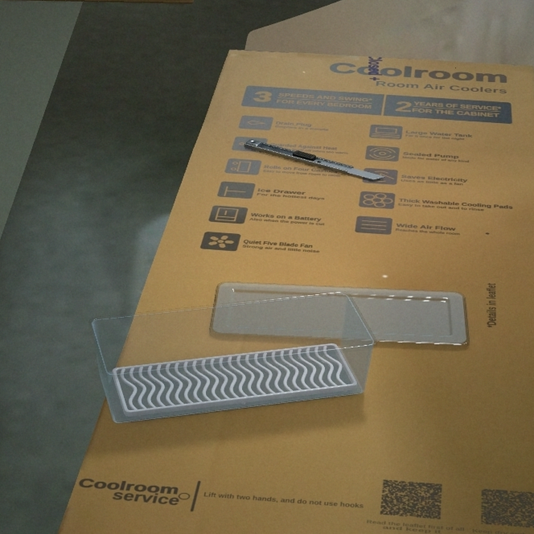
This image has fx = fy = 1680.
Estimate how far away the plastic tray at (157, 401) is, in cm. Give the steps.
Real span ≈ 29.6 cm
Opposite edges: (99, 371), (375, 337)
Span in pixels = √((375 − 99)² + (371 − 337)²) = 278 px
Distance from the camera = focal length × real span ÷ span in pixels = 1680 × 29.6 ÷ 278 = 178.9 cm
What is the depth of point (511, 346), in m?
1.86
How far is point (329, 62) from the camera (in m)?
2.58
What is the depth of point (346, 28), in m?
3.53
